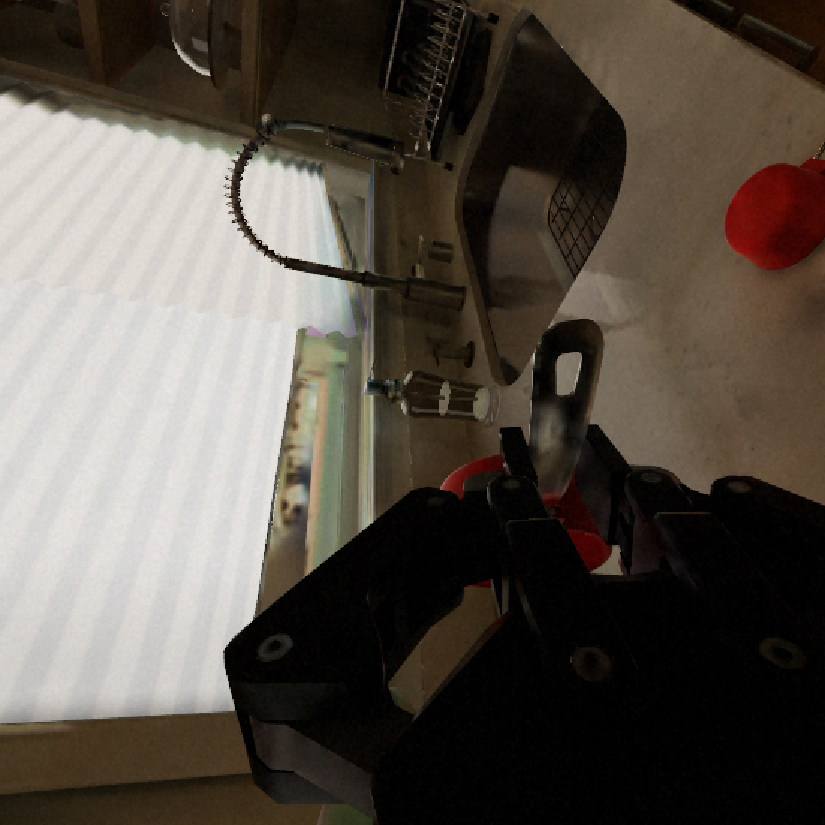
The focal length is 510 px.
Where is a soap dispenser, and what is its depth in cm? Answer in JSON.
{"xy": [442, 393], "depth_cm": 77.8}
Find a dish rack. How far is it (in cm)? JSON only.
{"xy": [431, 30], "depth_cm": 134.7}
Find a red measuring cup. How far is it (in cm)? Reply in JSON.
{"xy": [756, 214], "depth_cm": 32.1}
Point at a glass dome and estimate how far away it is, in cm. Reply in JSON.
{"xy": [195, 3], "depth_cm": 127.7}
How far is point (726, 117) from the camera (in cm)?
40.4
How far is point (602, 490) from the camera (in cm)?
14.0
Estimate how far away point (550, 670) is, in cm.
6.8
